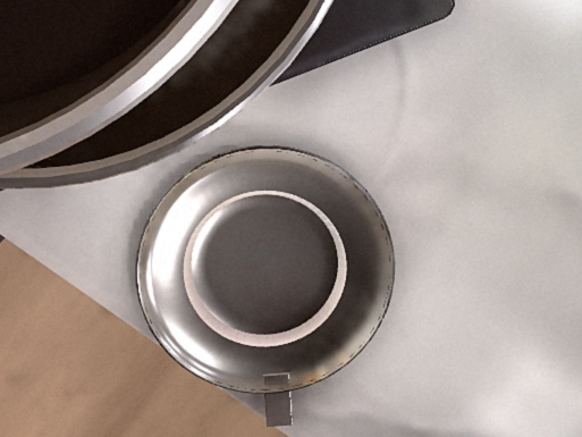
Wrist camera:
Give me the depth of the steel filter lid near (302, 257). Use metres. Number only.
0.244
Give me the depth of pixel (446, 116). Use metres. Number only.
0.237
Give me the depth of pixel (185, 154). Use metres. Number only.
0.236
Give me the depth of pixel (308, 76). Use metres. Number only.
0.233
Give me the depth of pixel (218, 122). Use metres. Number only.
0.111
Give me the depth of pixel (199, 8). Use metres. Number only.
0.062
